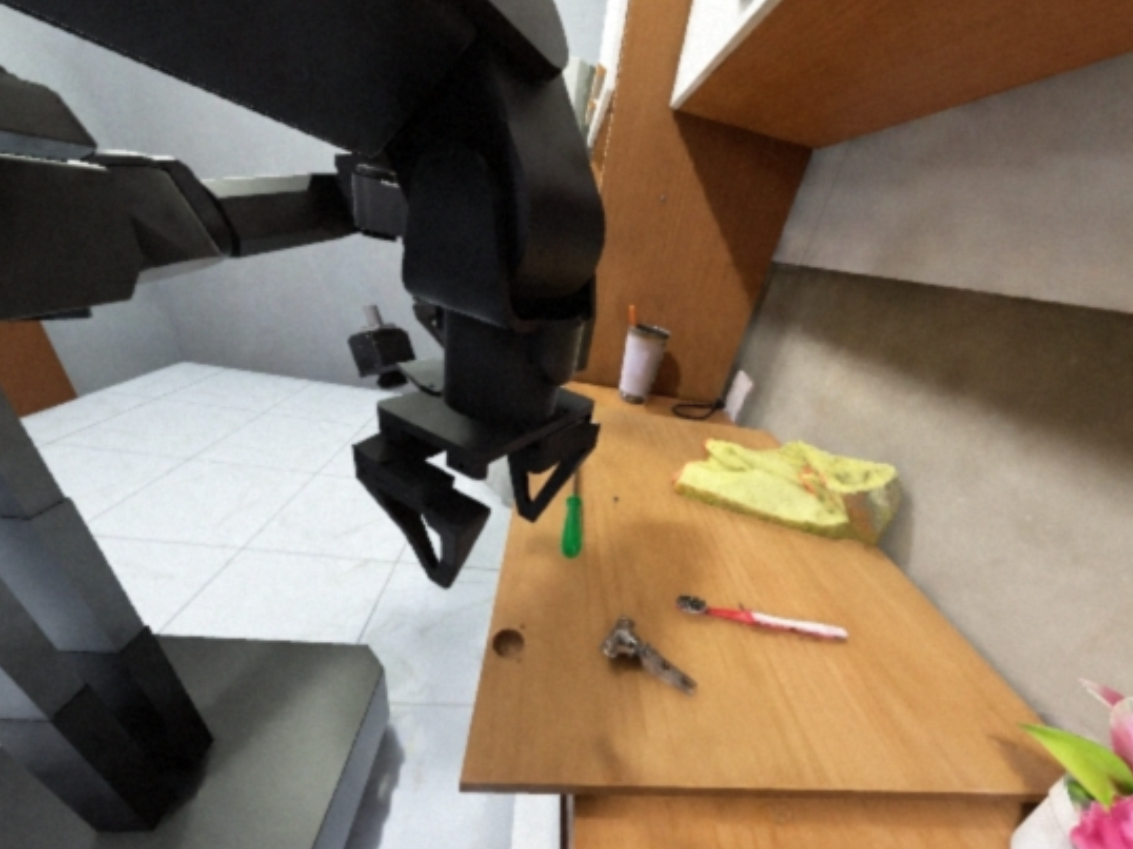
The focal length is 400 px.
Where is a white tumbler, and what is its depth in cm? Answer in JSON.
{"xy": [651, 340], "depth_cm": 86.7}
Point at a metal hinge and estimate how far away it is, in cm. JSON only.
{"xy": [622, 637], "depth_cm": 36.0}
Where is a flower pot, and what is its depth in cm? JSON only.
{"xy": [1119, 841], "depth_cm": 22.5}
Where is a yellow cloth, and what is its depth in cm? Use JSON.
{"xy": [771, 479], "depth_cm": 58.1}
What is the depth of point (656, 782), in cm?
27.1
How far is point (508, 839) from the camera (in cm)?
94.7
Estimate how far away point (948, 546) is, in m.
0.480
